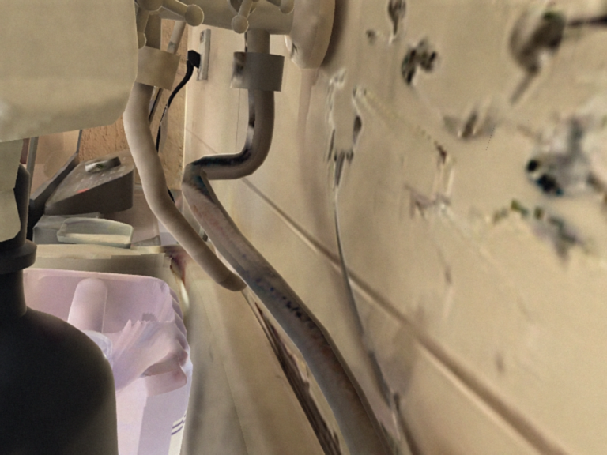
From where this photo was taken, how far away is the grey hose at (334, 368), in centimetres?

Around 22.0 centimeters.

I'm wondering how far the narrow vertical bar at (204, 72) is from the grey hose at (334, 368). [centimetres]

Around 71.7 centimeters.

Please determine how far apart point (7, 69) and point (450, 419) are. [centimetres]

Around 17.2 centimeters.

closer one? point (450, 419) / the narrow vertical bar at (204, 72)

Point (450, 419).

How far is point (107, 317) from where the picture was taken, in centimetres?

Around 48.4 centimeters.

